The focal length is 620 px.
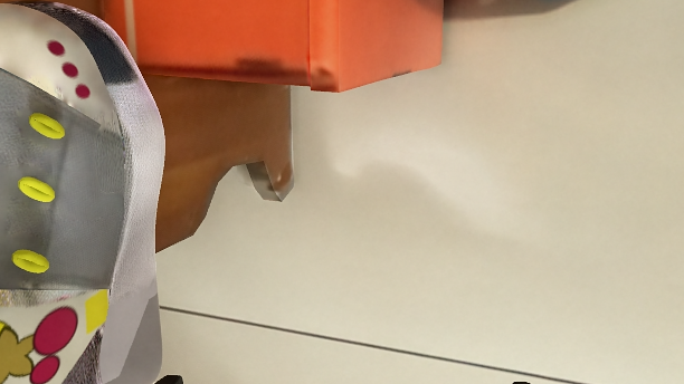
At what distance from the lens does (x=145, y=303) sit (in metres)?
0.25

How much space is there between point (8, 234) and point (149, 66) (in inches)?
5.73

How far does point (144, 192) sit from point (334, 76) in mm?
97

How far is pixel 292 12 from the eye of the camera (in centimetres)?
27.5

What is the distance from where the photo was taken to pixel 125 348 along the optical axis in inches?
9.86

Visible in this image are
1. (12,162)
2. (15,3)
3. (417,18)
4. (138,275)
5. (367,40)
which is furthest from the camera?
(417,18)

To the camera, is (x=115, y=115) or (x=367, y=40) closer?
(x=115, y=115)

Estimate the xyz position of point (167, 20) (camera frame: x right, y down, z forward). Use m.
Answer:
(-0.086, -0.084, 0.301)

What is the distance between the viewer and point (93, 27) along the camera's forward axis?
0.699 feet

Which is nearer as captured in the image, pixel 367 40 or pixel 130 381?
pixel 130 381

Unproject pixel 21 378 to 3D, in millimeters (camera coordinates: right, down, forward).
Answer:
(-109, 64, 210)

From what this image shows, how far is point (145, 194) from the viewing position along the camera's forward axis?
23.3 cm

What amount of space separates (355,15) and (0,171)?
0.547 feet

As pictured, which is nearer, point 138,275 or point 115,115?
point 115,115

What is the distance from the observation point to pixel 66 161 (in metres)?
0.20

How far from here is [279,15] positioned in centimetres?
27.8

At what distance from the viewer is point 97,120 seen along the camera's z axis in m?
0.21

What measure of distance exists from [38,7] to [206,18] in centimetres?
9.2

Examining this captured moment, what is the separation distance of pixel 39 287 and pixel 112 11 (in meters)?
0.17

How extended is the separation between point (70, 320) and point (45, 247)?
36 millimetres

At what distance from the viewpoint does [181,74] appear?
305 mm

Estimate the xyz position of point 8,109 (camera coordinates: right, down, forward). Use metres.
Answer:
(-0.102, -0.025, 0.188)

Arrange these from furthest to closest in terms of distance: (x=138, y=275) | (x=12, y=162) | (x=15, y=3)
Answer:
(x=138, y=275) > (x=15, y=3) > (x=12, y=162)
